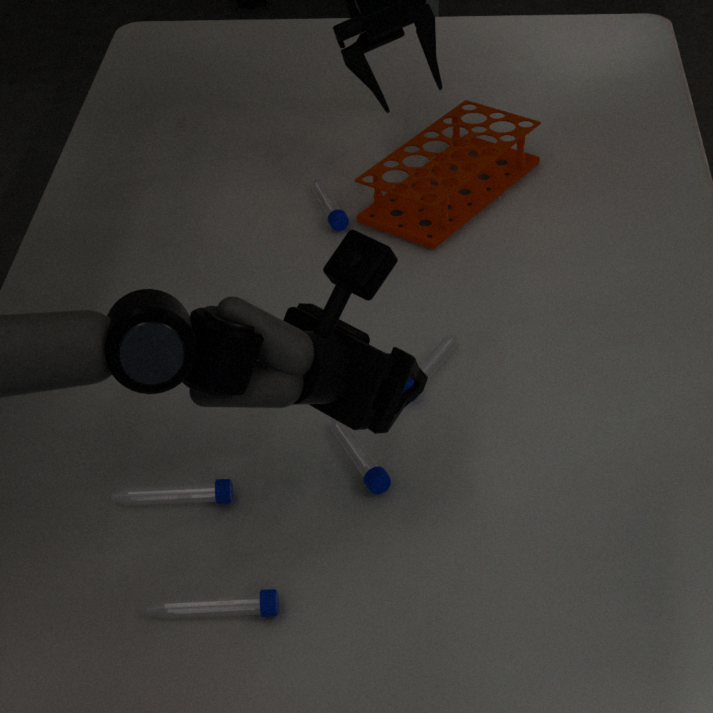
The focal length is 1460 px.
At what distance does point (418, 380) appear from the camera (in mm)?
1199

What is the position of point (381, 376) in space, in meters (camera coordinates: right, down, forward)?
(0.019, 0.015, 1.128)

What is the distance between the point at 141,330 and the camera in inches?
39.96

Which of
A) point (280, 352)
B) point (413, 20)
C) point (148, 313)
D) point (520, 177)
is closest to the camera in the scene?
point (148, 313)

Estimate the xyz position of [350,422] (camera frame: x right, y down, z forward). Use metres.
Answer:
(-0.005, 0.052, 1.140)

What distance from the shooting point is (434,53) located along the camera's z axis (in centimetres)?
155.4

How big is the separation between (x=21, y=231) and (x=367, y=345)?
2064 mm

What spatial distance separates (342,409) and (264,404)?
73 mm

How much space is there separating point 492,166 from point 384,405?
0.592 metres

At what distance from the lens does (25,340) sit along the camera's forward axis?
39.83 inches

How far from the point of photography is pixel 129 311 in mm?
1018

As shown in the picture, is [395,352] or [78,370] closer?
[78,370]

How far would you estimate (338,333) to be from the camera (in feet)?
3.764

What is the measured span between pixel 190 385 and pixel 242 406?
0.049 meters

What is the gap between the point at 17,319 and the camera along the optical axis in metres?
1.022

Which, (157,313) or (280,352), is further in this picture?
(280,352)

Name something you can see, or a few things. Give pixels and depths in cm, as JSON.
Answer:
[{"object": "blue capped tube", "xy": [249, 604], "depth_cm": 113.8}, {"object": "orange test tube rack", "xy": [439, 228], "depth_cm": 156.7}]

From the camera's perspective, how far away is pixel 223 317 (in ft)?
3.515
